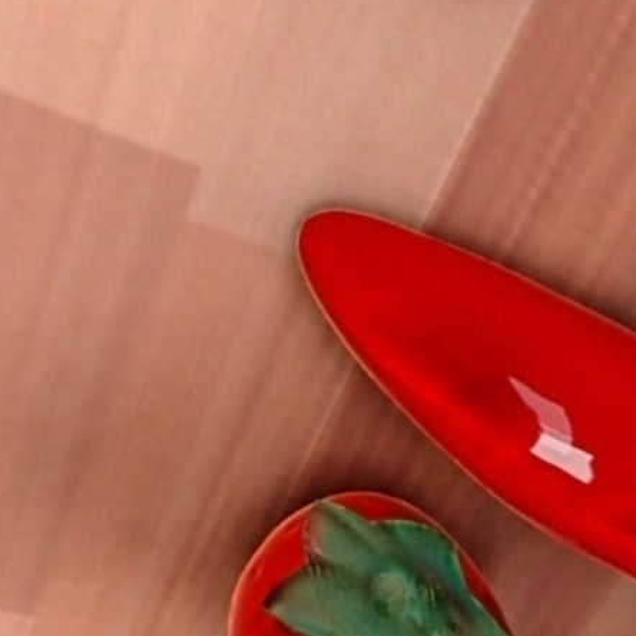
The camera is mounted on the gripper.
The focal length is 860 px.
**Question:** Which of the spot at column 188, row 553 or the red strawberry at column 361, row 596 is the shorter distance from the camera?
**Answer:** red strawberry at column 361, row 596

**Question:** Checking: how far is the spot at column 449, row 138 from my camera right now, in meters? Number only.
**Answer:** 0.109

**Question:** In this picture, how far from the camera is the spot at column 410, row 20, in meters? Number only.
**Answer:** 0.102

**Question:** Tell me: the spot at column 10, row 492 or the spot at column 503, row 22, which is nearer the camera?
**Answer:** spot at column 503, row 22

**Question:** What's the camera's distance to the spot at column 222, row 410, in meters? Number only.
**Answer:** 0.124

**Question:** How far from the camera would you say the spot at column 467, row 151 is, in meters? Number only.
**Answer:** 0.109

